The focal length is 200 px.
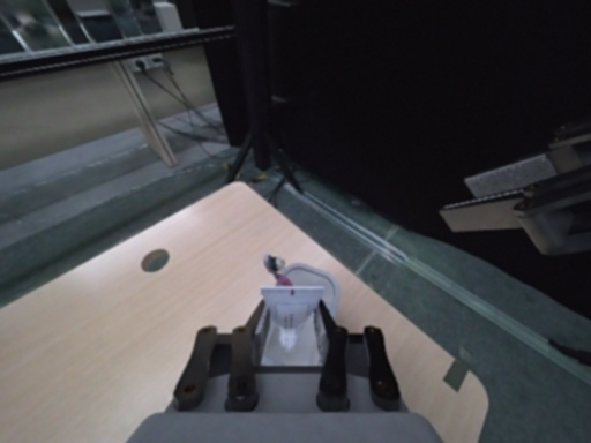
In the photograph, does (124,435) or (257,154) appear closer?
(124,435)

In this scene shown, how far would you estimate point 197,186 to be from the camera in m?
1.348

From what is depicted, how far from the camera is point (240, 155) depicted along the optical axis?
48.11 inches

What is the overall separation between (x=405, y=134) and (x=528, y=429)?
1241 millimetres

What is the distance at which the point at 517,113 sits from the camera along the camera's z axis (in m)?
0.760

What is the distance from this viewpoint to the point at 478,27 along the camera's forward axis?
2.348ft

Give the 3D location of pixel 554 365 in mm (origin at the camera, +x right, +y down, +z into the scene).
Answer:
(1018, 565, 803)

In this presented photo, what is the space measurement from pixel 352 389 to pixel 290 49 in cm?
149.3

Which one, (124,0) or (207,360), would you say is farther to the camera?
(124,0)

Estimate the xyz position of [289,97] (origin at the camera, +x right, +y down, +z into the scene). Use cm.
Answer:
(-4.2, -81.6, 134.4)

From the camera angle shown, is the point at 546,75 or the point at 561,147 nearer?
the point at 561,147

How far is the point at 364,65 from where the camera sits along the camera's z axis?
1036 mm

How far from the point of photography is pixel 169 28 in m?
1.115

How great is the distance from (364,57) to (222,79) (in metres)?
0.731

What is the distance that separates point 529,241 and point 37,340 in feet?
5.171

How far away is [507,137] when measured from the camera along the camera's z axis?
0.814 metres

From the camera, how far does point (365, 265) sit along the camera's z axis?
103.6 centimetres
